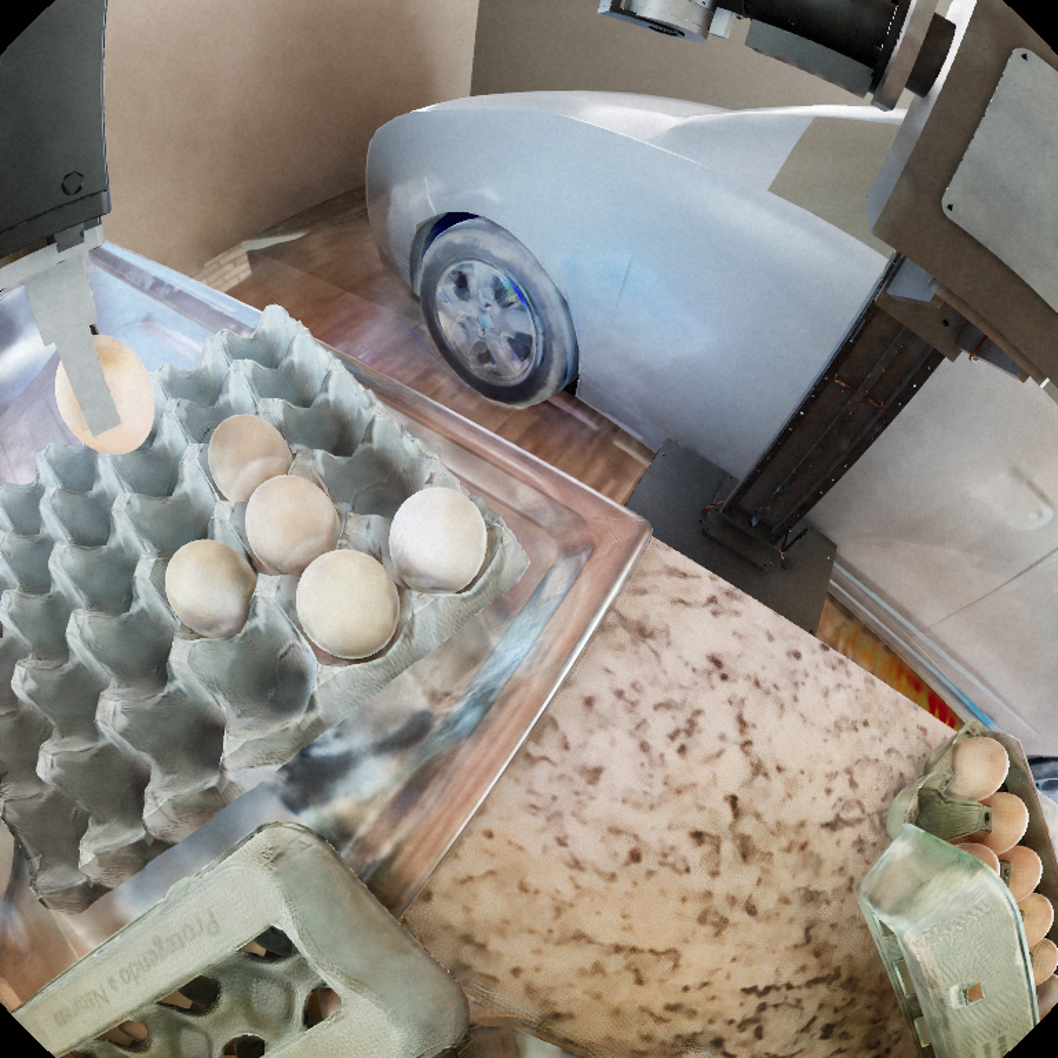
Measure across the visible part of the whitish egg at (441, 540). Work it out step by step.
Physical span ≈ 4.1 cm
Endpoints: (390, 540), (486, 540)
Apparent span = 486 - 390 = 96 px
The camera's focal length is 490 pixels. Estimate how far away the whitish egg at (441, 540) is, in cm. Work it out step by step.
Distance from the camera = focal length * physical span / apparent span = 490 * 4.1 / 96 = 20.9 cm
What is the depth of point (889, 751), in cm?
22.5
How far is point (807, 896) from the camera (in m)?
0.180
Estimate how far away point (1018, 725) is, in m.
0.807
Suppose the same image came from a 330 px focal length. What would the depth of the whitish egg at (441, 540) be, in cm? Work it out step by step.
Distance from the camera = focal length * physical span / apparent span = 330 * 4.1 / 96 = 14.1 cm
